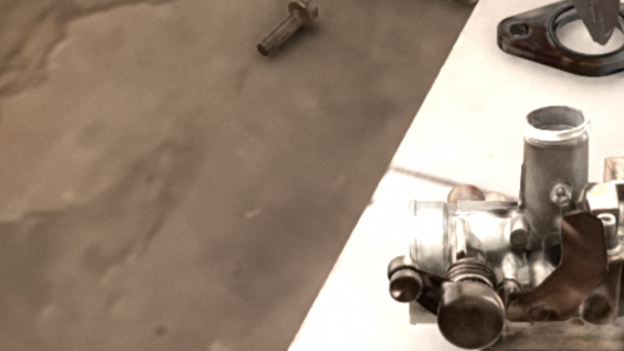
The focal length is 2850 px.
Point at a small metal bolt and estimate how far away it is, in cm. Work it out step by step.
Position in the image: (308, 11)
Edge pixels: (261, 54), (313, 2)
Apparent size = sqrt((313 - 261)**2 + (54 - 2)**2) = 74 px
Actual size ~ 2.7 cm
Distance from the camera = focal length * actual size / apparent size = 2850 * 2.7 / 74 = 104.0 cm
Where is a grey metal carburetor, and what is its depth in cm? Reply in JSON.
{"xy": [588, 296], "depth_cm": 79.3}
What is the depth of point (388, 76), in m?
1.00
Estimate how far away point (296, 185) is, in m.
0.96
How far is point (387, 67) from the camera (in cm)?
100.4
